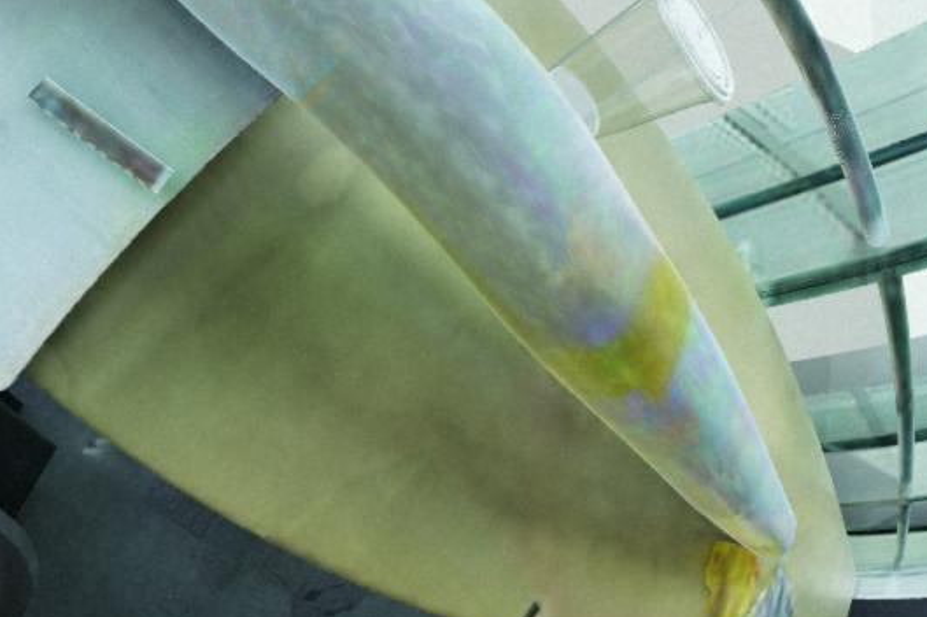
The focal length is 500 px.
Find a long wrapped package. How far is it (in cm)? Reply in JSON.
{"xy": [340, 56], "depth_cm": 14.0}
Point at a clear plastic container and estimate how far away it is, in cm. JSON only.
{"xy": [712, 69], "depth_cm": 25.2}
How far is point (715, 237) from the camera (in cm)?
46.2
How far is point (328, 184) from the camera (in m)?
0.228
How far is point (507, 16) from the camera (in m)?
0.341
